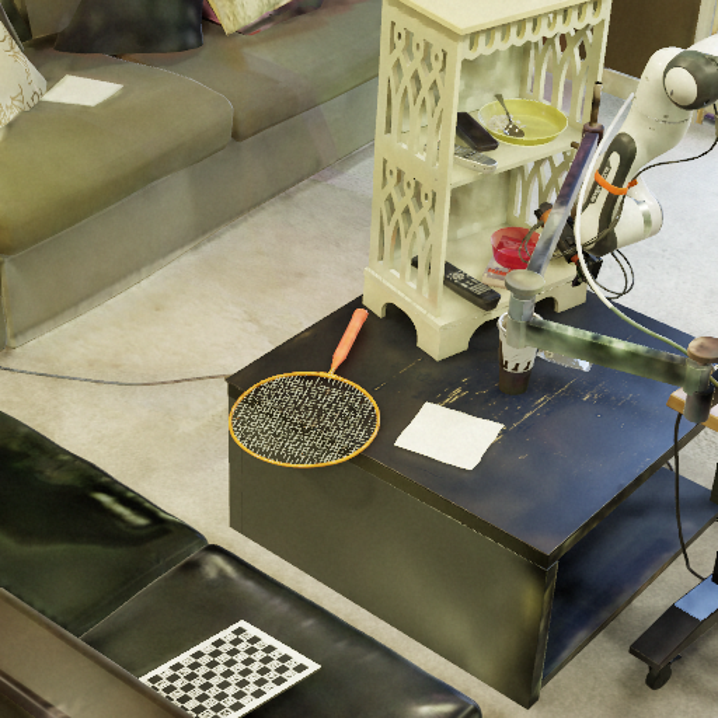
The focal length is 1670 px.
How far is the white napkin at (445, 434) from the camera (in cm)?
338.1
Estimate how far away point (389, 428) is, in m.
3.280
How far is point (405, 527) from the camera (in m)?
3.223
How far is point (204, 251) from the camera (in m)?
4.550
